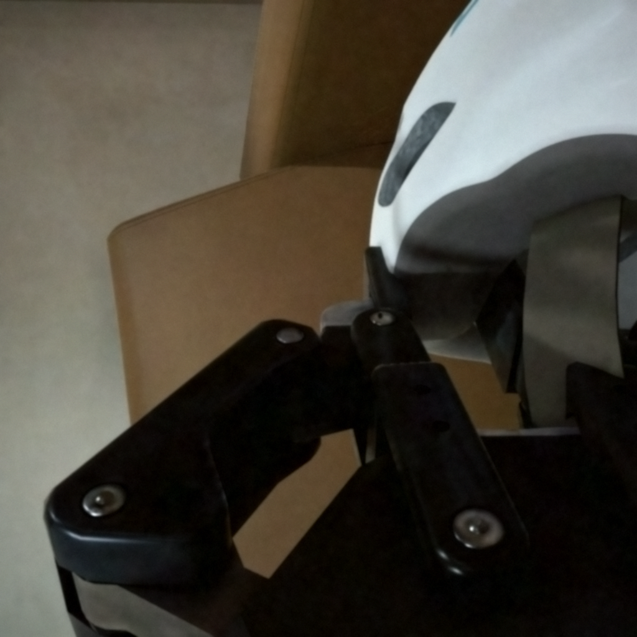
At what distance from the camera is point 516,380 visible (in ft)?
0.461

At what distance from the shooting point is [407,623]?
7.0 centimetres

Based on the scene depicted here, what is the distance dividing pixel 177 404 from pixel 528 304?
0.063 m

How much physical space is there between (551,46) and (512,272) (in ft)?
0.189

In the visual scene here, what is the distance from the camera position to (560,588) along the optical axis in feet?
0.242

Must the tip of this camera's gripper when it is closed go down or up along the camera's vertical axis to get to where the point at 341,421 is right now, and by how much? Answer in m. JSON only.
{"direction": "down", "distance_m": 0.030}

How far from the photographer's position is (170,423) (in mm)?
96

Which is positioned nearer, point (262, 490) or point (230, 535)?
point (230, 535)

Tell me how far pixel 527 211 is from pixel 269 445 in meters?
0.066

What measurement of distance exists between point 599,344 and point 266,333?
0.057m

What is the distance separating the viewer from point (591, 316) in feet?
0.344

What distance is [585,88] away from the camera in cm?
9.9

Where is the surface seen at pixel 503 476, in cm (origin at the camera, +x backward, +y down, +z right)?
(-9.1, 2.2, 2.6)

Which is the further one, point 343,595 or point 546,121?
point 546,121

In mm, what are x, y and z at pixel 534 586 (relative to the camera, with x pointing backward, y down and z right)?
(-74, 31, 25)

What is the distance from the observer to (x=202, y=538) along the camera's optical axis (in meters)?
0.079

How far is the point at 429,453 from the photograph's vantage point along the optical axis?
0.277 feet

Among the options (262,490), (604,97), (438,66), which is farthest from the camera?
(438,66)

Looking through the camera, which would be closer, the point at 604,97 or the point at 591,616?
the point at 591,616

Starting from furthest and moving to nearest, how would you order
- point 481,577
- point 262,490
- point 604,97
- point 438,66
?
1. point 438,66
2. point 262,490
3. point 604,97
4. point 481,577

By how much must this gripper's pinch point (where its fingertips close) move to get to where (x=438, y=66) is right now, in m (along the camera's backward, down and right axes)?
(0.021, -0.049, -0.002)

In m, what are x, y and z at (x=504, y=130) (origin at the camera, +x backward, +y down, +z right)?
(-0.110, -0.032, 0.032)

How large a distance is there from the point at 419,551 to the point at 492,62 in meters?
0.087

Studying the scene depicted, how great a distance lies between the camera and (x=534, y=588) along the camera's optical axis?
74 millimetres

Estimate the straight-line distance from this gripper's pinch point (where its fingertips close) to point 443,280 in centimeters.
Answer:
2.5

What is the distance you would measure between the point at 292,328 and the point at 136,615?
56 mm
